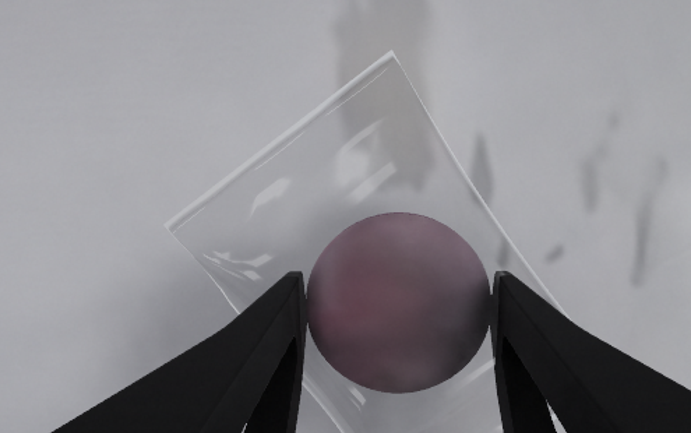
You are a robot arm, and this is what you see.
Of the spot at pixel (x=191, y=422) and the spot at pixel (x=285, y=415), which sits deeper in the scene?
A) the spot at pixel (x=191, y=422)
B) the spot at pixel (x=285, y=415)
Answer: B
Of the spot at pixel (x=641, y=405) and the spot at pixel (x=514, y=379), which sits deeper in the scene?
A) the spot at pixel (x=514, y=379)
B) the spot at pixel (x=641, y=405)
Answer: A
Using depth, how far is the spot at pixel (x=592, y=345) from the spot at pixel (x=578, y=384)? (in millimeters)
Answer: 13 millimeters
